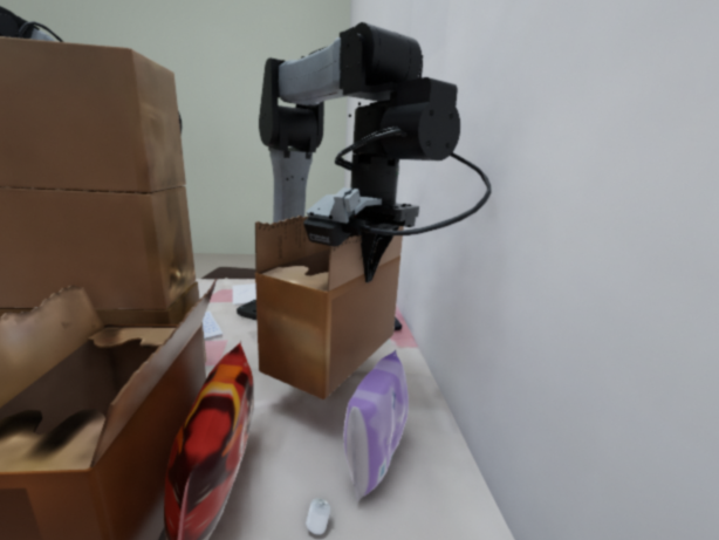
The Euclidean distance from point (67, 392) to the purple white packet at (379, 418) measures 30.8cm.
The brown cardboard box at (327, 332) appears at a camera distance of 39.6cm.
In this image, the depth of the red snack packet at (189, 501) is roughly 25.8cm.
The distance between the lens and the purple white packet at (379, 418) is 34.8cm.
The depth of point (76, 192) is 39.0cm.
